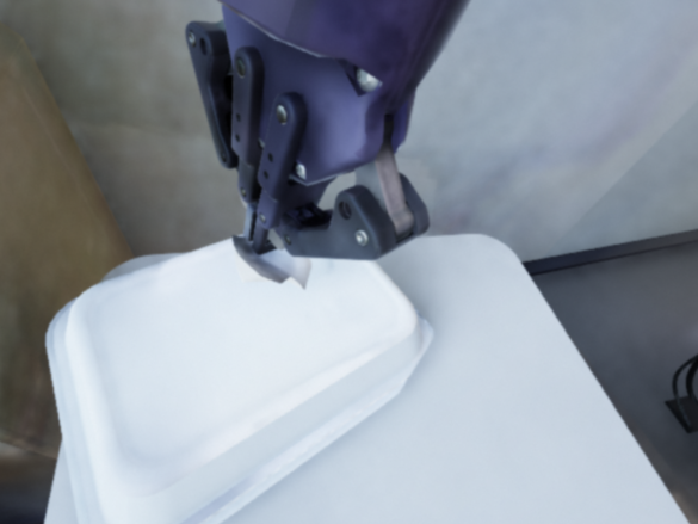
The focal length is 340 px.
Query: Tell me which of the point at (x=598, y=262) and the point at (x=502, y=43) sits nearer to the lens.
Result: point at (x=502, y=43)
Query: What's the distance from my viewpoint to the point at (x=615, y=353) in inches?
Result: 43
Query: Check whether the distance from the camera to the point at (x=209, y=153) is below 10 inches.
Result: No.
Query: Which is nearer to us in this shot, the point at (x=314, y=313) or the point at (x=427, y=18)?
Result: point at (x=427, y=18)
